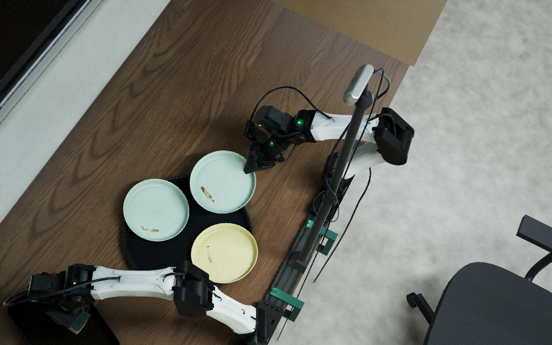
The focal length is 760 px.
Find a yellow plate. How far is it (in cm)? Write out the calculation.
Location: (234, 257)
Edges: (203, 230), (247, 273)
Span in the image = √((247 - 203)² + (273 - 230)²) = 62 px
True span ≈ 17.9 cm
Distance = focal length · true span / span in the image = 760 · 17.9 / 62 = 219.4 cm
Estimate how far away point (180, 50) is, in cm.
243.0
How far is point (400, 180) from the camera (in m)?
3.180
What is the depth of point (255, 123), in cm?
200.2
